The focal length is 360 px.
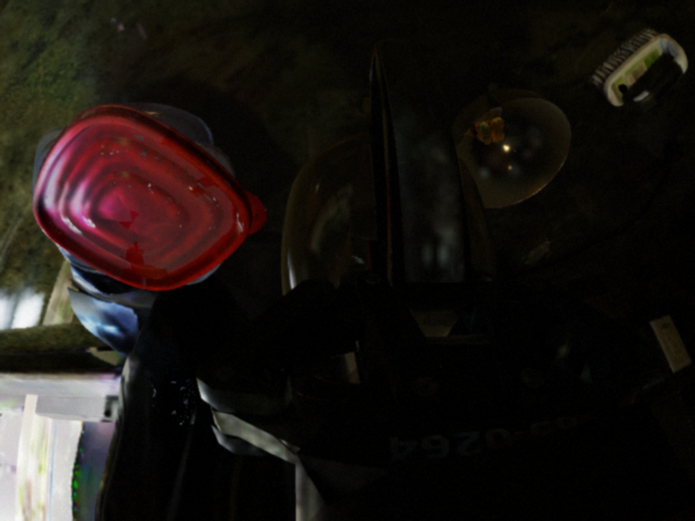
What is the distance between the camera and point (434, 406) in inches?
2.68

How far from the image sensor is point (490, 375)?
0.082 metres

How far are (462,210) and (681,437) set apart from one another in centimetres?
71.0

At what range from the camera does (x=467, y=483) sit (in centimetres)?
3.8

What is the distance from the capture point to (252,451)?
0.284 ft

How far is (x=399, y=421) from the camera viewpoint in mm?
71

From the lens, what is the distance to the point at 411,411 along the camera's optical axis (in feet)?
0.227

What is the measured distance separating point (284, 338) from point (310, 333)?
2.6cm

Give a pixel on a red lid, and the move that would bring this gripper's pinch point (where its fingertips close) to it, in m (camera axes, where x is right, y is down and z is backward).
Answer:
(144, 232), offset (-0.177, -0.020, -0.062)

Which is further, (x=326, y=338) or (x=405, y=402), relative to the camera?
(x=326, y=338)

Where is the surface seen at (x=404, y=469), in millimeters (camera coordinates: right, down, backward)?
(8, 29, -43)

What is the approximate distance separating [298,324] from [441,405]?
50 millimetres

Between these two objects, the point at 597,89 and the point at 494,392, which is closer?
the point at 494,392

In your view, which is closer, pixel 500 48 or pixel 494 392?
pixel 494 392

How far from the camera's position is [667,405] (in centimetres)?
43.9

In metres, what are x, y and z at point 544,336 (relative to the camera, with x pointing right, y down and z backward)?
(0.077, 0.030, -0.125)

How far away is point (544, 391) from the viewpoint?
6.9 centimetres
